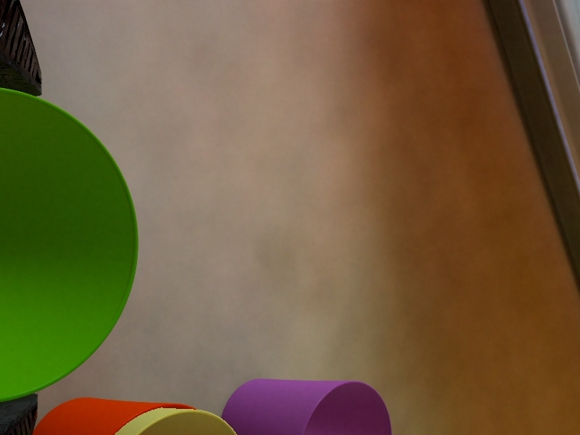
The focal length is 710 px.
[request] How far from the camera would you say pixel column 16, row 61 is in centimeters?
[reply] Around 16.4 cm.
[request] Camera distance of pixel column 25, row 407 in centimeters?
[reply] Around 17.4 cm.
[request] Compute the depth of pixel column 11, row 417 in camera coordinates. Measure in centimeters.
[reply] Around 16.5 cm.
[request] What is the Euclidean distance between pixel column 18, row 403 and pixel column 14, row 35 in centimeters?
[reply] Around 9.0 cm.
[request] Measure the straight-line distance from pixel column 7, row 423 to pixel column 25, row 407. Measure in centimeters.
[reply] Around 1.3 cm.
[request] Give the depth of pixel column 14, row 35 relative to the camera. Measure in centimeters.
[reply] Around 16.4 cm.
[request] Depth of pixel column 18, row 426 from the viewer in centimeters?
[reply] Around 16.7 cm.
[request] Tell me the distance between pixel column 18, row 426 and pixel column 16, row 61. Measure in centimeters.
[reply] Around 8.6 cm.
